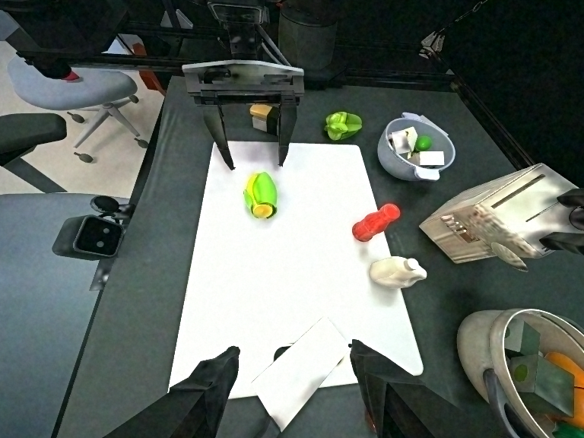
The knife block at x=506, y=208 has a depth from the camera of 17.1 centimetres.
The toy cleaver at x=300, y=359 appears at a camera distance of 18.7 centimetres.
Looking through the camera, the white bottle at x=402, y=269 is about 18.1 centimetres away.
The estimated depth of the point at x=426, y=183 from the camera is 32.1 centimetres.
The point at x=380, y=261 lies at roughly 21.8 centimetres from the camera.
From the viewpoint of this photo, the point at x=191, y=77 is 20.7 centimetres away.
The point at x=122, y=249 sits 22.4 centimetres from the camera.
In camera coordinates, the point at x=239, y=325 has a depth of 19.7 centimetres.
